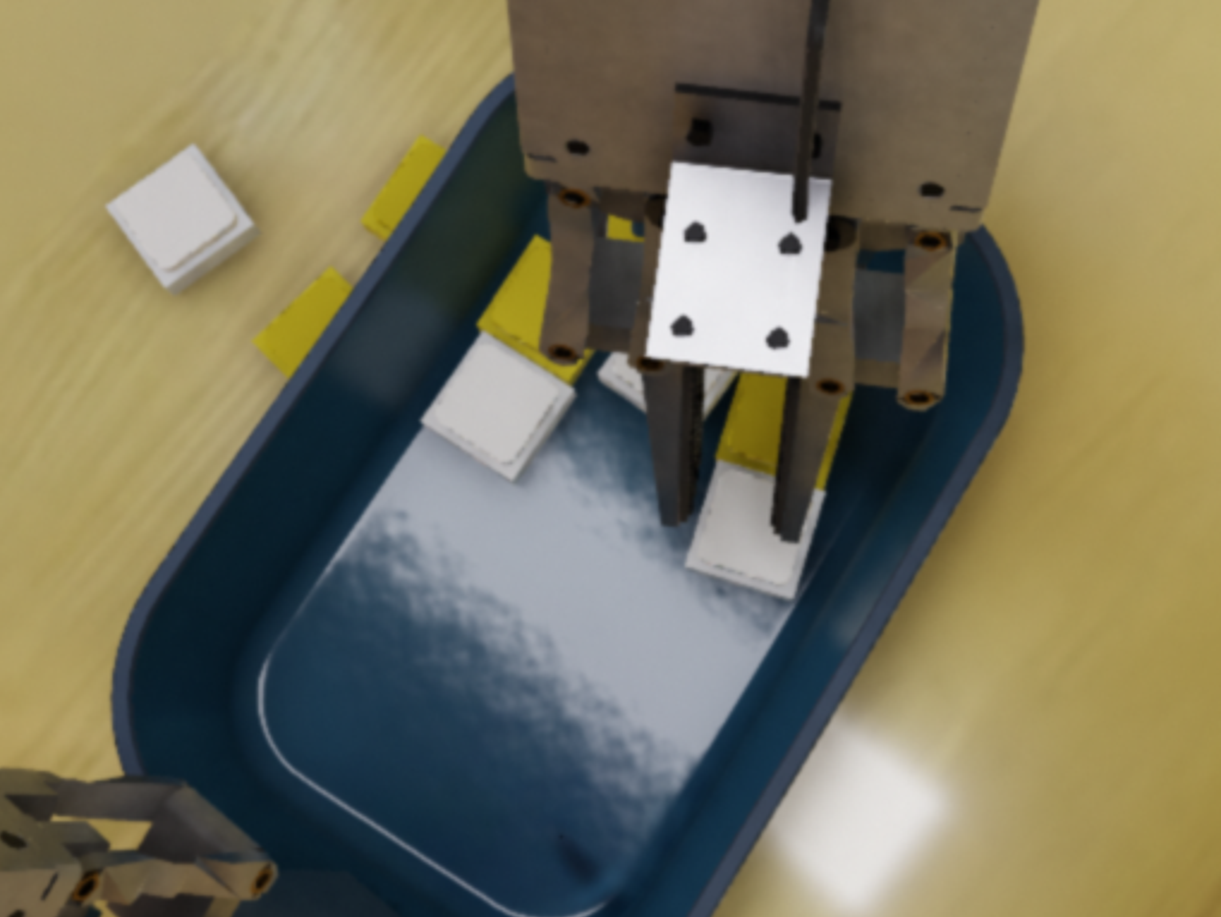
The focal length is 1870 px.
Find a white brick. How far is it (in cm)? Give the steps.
Position in the image: (518, 410)
Opposite edges: (451, 376), (545, 438)
Size in pixels = √((545 − 451)² + (438 − 376)²) = 113 px
Real size ≈ 3.1 cm
Depth = focal length × real size / size in pixels = 1870 × 3.1 / 113 = 51.3 cm
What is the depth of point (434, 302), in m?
0.516
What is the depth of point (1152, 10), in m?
0.559
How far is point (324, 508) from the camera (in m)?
0.520
